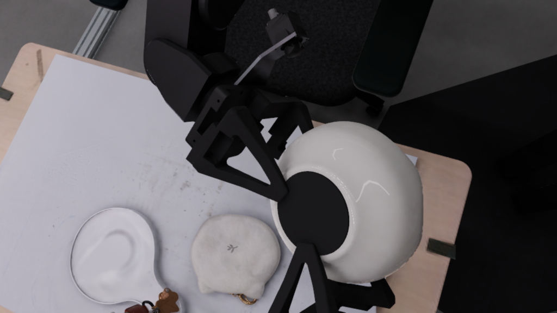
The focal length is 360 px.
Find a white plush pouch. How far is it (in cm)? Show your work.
Position in the image: (218, 243)
Opposite edges: (191, 246), (276, 267)
Size in the image = √((276 − 191)² + (267 − 246)²) = 88 px
True size ≈ 15.1 cm
Depth = focal length × true size / size in the image = 360 × 15.1 / 88 = 61.8 cm
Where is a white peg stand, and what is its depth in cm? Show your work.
Position in the image: (105, 270)
Opposite edges: (117, 303), (120, 207)
Size in the image = √((120 − 117)² + (303 − 207)²) = 96 px
True size ≈ 16.7 cm
Depth = focal length × true size / size in the image = 360 × 16.7 / 96 = 62.6 cm
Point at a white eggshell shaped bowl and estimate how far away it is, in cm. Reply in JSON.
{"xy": [350, 187], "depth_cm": 25.9}
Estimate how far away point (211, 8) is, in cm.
33.4
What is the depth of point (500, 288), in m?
0.889
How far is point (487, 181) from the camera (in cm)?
94.7
